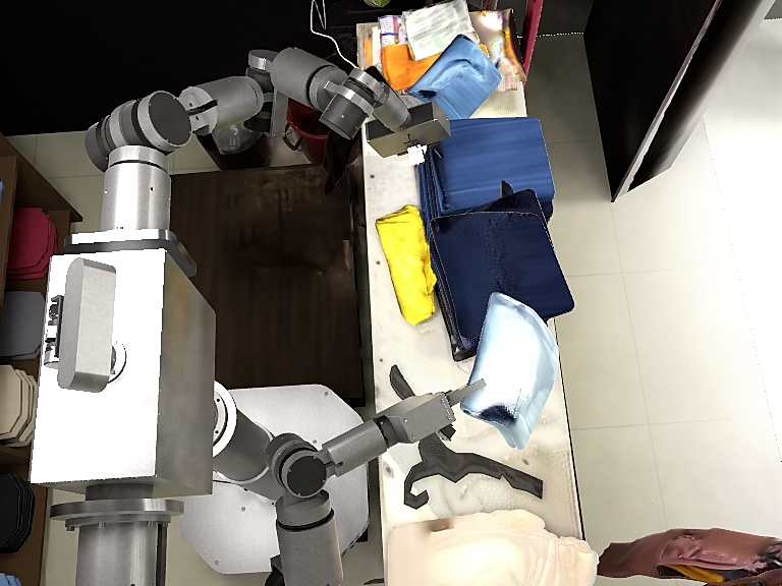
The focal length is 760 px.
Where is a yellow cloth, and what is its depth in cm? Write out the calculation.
Location: (405, 276)
Edges: (395, 211), (426, 319)
Apparent span = √((426 - 395)² + (319 - 211)²) = 112 px
Physical span ≈ 26.5 cm
Depth = focal length · physical span / apparent span = 760 · 26.5 / 112 = 179.8 cm
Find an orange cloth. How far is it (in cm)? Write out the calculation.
Location: (402, 68)
Edges: (382, 67), (429, 67)
Apparent span = 429 - 382 = 47 px
Physical span ≈ 11.8 cm
Depth = focal length · physical span / apparent span = 760 · 11.8 / 47 = 190.8 cm
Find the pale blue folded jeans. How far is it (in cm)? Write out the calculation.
Location: (520, 383)
Edges: (497, 429), (530, 308)
Apparent span = √((530 - 497)² + (429 - 308)²) = 125 px
Physical span ≈ 20.2 cm
Depth = focal length · physical span / apparent span = 760 · 20.2 / 125 = 122.8 cm
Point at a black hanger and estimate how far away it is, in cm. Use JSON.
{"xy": [468, 462], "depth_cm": 155.8}
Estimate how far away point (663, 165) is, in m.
3.060
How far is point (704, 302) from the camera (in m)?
2.953
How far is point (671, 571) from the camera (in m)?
1.497
